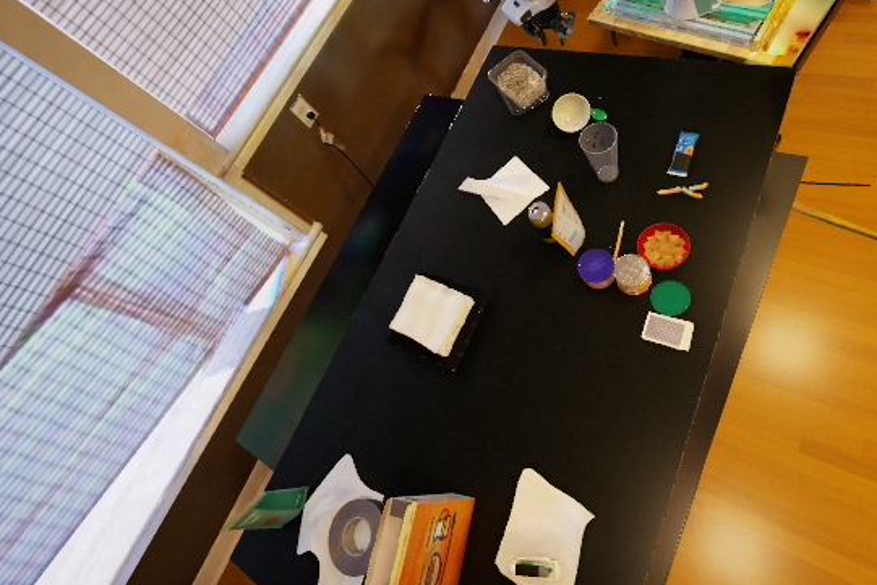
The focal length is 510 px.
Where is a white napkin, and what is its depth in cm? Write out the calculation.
Position in the image: (563, 527)
Edge pixels: (507, 525), (580, 547)
Size in pixels = √((580 - 507)² + (547 - 525)²) = 76 px
True size ≈ 16.4 cm
Depth = focal length × true size / size in pixels = 510 × 16.4 / 76 = 110.1 cm
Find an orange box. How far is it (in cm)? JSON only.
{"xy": [436, 546], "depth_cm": 101.8}
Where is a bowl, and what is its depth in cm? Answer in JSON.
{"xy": [561, 111], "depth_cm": 153.7}
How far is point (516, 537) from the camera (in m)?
1.112
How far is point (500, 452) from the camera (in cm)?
120.4
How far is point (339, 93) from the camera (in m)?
2.056
